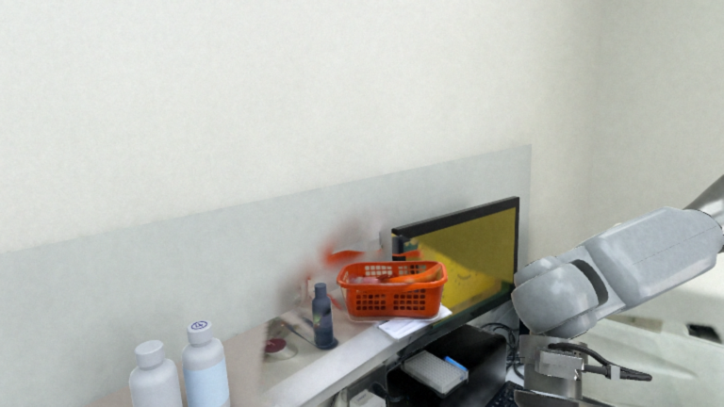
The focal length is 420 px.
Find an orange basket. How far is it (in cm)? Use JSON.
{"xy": [411, 285], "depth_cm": 64.5}
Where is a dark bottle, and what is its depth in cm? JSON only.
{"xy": [323, 340], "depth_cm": 61.9}
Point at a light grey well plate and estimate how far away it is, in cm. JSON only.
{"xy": [440, 372], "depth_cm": 91.1}
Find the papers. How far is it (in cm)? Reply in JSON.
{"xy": [413, 327], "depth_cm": 65.7}
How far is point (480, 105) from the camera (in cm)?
126.5
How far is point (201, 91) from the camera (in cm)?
61.2
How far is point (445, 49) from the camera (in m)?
1.09
